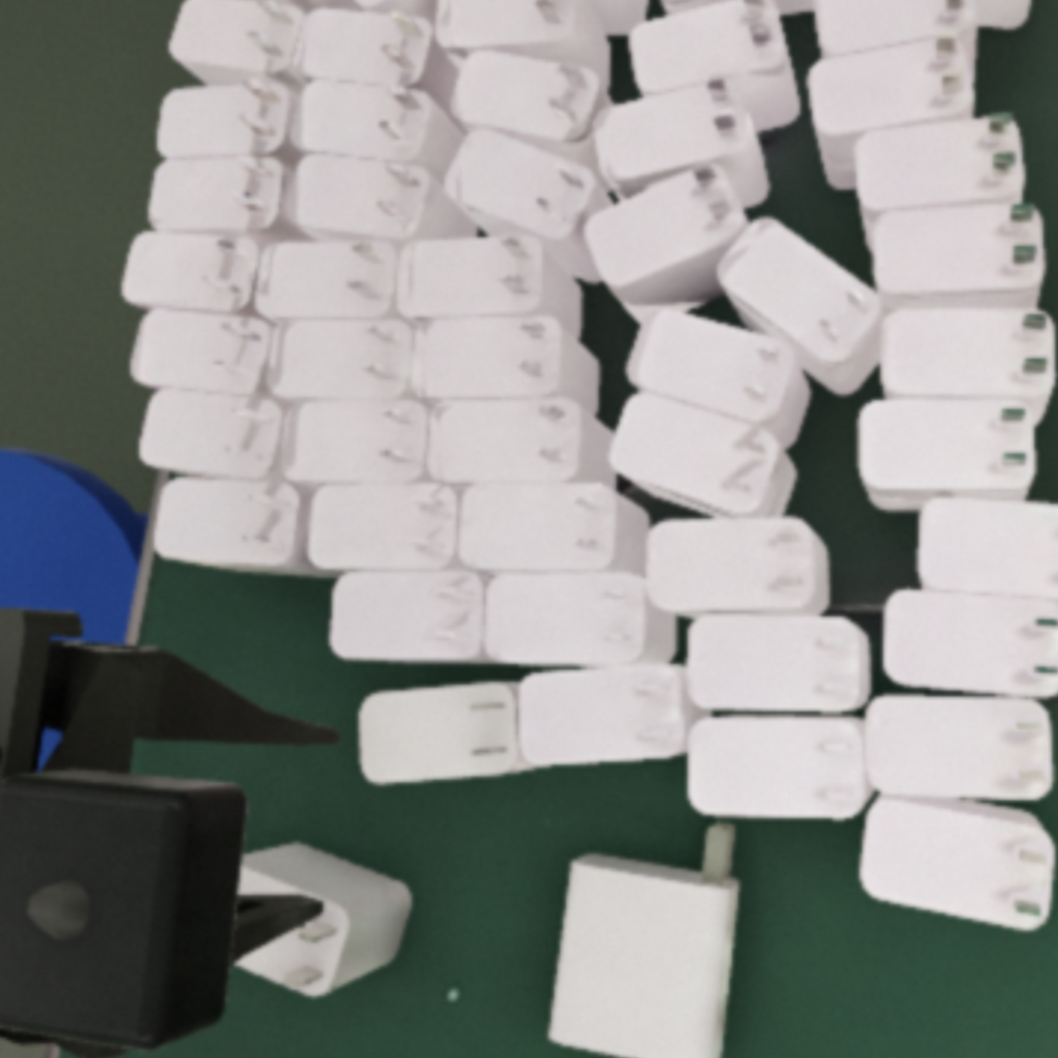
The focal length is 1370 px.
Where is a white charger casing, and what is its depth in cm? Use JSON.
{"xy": [457, 712], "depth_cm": 41.7}
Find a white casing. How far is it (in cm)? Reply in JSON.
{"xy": [564, 706], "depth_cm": 41.0}
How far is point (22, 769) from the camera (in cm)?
29.1
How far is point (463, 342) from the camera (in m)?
0.448
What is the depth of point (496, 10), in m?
0.477
